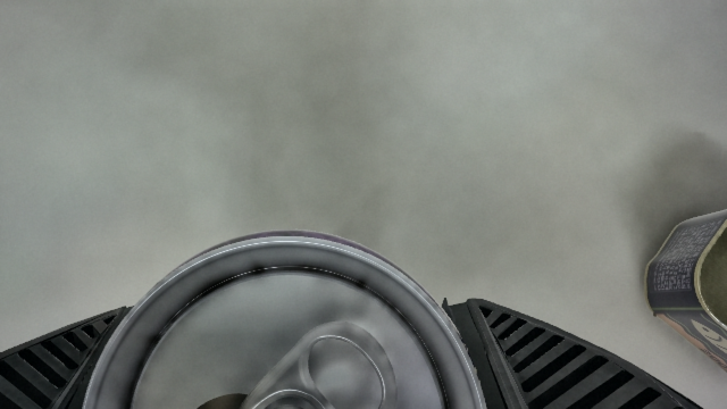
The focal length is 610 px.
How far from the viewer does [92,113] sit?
10.82 inches

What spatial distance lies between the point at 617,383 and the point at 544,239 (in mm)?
181

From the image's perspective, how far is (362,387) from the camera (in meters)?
0.083

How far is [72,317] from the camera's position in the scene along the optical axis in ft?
0.860

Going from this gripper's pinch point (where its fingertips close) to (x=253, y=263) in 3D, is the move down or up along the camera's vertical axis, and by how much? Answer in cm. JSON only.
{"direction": "up", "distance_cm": 2.2}

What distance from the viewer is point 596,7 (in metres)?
0.294

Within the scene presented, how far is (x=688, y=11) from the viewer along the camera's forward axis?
0.973ft

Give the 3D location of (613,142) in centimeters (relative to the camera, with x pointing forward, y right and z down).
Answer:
(28.5, 11.8, -2.9)

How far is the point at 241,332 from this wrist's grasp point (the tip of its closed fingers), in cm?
4.6

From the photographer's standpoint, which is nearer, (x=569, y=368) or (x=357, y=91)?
(x=569, y=368)

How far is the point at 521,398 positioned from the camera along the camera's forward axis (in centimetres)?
9.5

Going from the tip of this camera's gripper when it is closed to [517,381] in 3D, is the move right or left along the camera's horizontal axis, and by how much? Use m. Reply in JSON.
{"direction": "right", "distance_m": 0.038}

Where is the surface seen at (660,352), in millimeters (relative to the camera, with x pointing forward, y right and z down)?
(273, 133, 67)

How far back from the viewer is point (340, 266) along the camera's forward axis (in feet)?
0.281

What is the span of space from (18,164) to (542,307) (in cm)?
24.2

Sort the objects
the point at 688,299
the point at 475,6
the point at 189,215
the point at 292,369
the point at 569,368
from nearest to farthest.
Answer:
the point at 292,369 → the point at 569,368 → the point at 688,299 → the point at 189,215 → the point at 475,6

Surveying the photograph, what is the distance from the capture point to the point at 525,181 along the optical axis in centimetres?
28.1

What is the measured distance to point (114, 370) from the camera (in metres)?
0.080

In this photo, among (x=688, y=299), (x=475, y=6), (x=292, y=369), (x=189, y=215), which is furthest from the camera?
(x=475, y=6)

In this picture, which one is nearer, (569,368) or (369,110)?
(569,368)

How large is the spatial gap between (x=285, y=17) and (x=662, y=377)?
0.780 feet

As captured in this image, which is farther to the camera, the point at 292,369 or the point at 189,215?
the point at 189,215

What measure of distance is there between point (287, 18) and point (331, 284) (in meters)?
0.225

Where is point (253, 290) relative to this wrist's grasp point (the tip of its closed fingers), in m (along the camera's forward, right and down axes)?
(-0.043, -0.003, -0.018)

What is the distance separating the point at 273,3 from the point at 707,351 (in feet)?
0.822

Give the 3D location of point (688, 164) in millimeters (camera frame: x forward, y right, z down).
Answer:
(286, 153, -19)

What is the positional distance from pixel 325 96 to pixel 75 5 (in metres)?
0.123
